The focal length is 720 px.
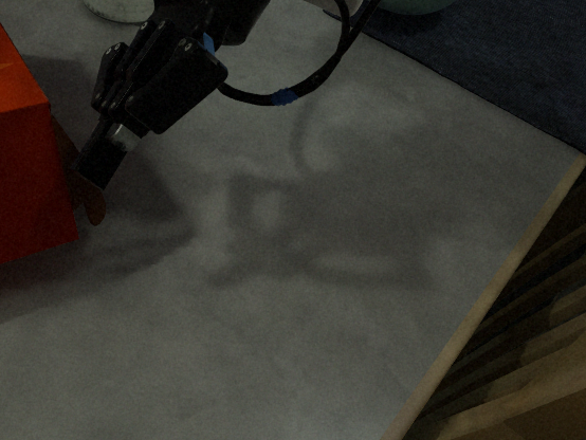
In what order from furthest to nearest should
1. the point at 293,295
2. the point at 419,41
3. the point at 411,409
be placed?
1. the point at 419,41
2. the point at 293,295
3. the point at 411,409

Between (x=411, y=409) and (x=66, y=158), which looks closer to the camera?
(x=66, y=158)

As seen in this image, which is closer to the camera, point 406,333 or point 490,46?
point 406,333

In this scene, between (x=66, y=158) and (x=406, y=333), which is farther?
(x=406, y=333)

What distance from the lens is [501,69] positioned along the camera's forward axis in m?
0.79

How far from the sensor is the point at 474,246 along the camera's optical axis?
0.61 metres

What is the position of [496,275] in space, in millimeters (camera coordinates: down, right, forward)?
(43, 158, 592)

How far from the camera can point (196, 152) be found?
1.935 feet

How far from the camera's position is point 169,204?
546 mm

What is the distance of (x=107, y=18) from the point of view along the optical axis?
0.67 meters

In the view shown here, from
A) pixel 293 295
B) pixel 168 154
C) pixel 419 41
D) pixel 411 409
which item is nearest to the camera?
pixel 411 409

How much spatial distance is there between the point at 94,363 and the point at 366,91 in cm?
38.9

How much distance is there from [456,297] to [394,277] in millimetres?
49

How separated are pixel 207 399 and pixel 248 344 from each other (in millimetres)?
50

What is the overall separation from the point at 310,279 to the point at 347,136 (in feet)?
0.56

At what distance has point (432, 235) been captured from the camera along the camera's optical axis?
0.60m

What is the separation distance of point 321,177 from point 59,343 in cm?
26.3

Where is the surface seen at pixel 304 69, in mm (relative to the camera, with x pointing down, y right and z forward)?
(-146, 10, 703)

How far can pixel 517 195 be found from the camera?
664mm

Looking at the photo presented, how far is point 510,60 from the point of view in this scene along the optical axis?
2.630 feet

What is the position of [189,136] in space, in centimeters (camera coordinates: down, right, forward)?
(-7.0, -8.7, 60.0)

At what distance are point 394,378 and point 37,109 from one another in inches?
11.57

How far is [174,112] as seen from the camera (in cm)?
41.3
